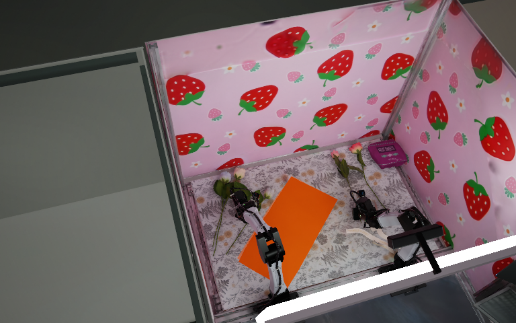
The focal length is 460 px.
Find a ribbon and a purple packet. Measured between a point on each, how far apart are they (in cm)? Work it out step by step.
Ribbon: pixel (368, 235), depth ≈ 231.5 cm
Purple packet: pixel (383, 150), depth ≈ 254.5 cm
Difference in the image plane ≈ 45.6 cm
Depth difference = 254.5 - 231.5 = 23.0 cm
Straight-line distance = √(difference in the image plane² + depth difference²) = √(45.6² + 23.0²) = 51.1 cm
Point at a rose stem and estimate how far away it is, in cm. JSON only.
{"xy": [344, 167], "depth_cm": 249.2}
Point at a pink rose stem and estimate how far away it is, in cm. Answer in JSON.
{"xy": [356, 146], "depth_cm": 254.3}
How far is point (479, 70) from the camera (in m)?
1.831
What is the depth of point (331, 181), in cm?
248.5
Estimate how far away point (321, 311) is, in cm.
120.4
